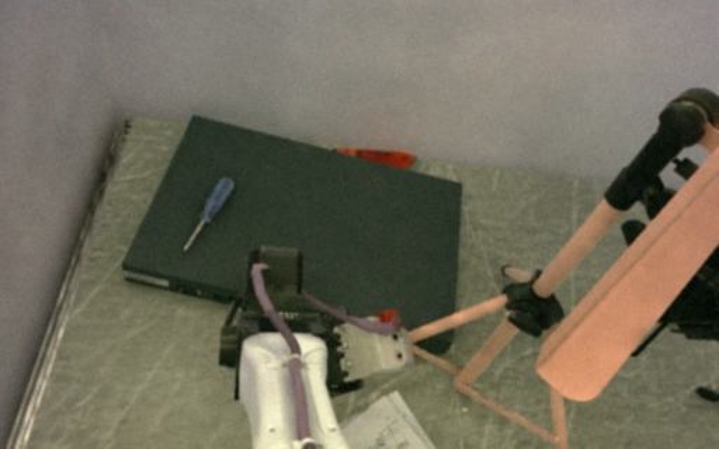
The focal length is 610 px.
* **the spot at pixel x=194, y=167 distance from the sheet music page seen at x=405, y=413:** 453 mm
* **farther one between the sheet music page seen at x=405, y=413 and the spot at pixel x=462, y=167:** the spot at pixel x=462, y=167
* **closer one (the spot at pixel x=7, y=442, the spot at pixel x=565, y=114):** the spot at pixel x=7, y=442
* **the spot at pixel x=451, y=312 depth (from camera):** 827 mm
* **the spot at pixel x=194, y=167 distance from viewpoint:** 886 mm
* **the spot at pixel x=63, y=336 z distance from camera:** 746 mm
* **distance from camera to the spot at pixel x=84, y=206:** 889 mm
* **Distance (the spot at pixel x=565, y=114, the spot at pixel x=7, y=442):** 918 mm
